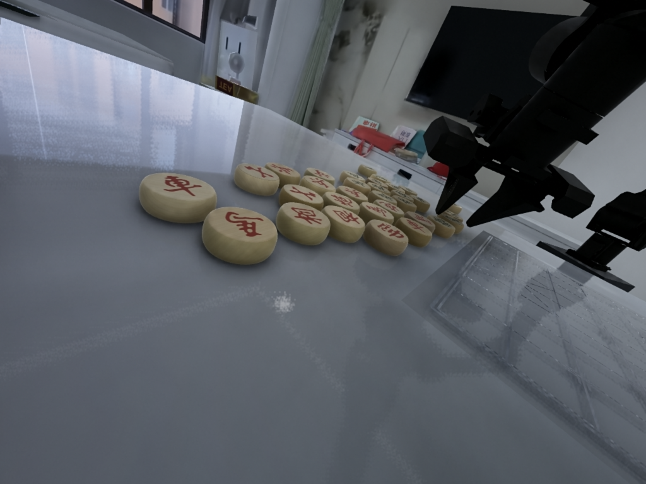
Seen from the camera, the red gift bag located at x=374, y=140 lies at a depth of 1.88 metres.
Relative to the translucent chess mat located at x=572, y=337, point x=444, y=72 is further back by 1.47 metres.
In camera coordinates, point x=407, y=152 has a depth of 1.73 metres.
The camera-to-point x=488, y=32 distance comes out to 1.46 metres.
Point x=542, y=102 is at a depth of 0.22 metres.
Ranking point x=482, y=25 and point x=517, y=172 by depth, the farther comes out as point x=482, y=25.
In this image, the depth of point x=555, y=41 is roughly 0.23 metres.
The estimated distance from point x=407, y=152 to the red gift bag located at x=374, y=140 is 0.30 metres.
